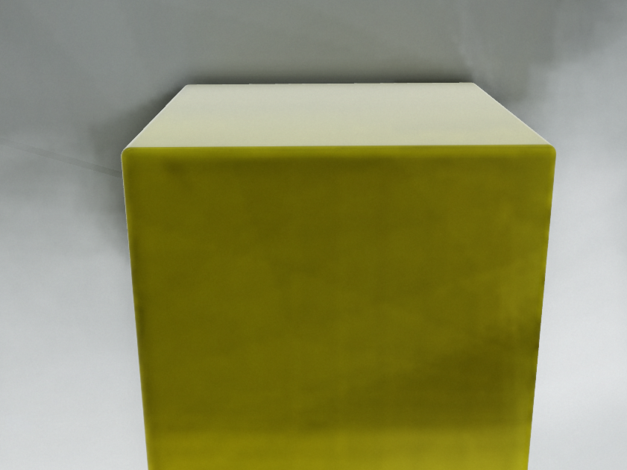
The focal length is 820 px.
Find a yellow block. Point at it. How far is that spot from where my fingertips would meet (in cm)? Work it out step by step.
Where the fingertips would meet: at (342, 314), depth ≈ 10.8 cm
Yellow block: at (296, 309), depth ≈ 9.8 cm
Ahead = object depth - fingertip depth = 9.8 - 10.8 = -1.0 cm
Right of the fingertips ≈ -0.6 cm
Down from the fingertips ≈ -0.1 cm
Straight-line distance = √(ahead² + right² + down²) = √((-1.0)² + (-0.6)² + (-0.1)²) = 1.2 cm
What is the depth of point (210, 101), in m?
0.12
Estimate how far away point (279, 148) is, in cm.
9.3
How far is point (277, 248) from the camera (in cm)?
9.6
